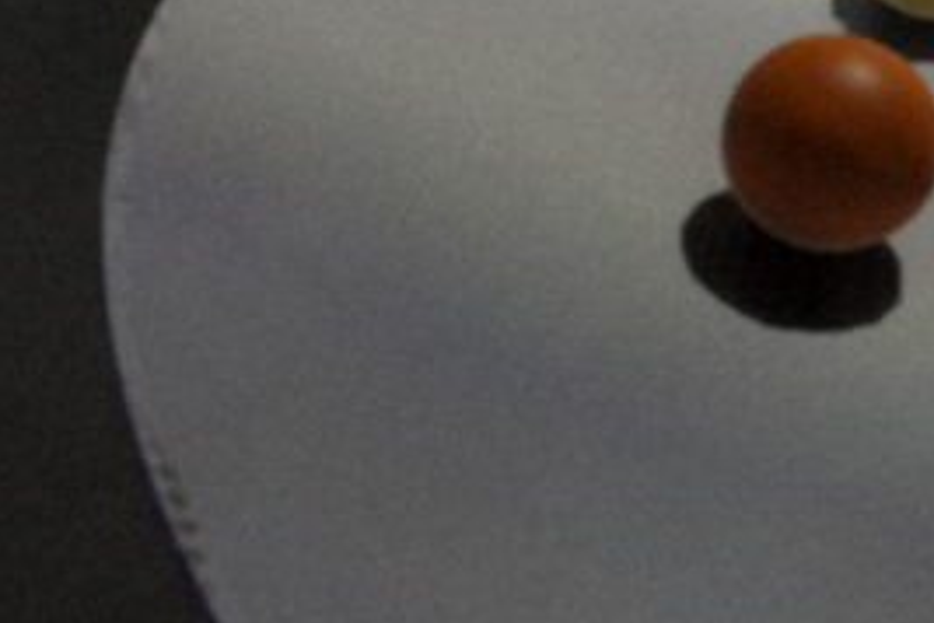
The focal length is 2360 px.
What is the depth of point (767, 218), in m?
0.761
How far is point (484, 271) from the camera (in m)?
0.743
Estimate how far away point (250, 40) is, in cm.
83.3
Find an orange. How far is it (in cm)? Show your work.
Pixel: (830, 110)
Edges: (832, 35), (832, 252)
Apparent span = 252 - 35 = 217 px
Real span ~ 6.9 cm
Depth = focal length * real span / apparent span = 2360 * 6.9 / 217 = 75.0 cm
